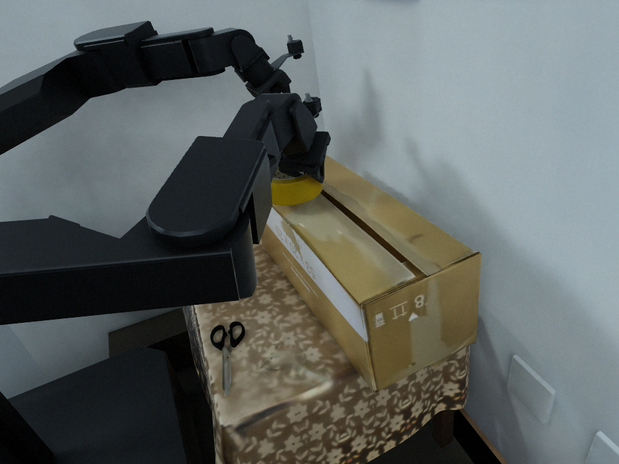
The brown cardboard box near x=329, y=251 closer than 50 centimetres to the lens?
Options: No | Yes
No

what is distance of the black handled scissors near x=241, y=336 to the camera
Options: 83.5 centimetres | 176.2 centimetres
83.5 centimetres

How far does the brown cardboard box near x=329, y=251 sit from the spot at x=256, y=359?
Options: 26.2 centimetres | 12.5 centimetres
26.2 centimetres

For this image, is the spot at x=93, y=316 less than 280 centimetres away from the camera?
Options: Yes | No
Yes

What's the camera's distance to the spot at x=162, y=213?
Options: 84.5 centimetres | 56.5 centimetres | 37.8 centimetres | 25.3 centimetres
37.8 centimetres

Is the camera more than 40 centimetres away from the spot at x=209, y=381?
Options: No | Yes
Yes

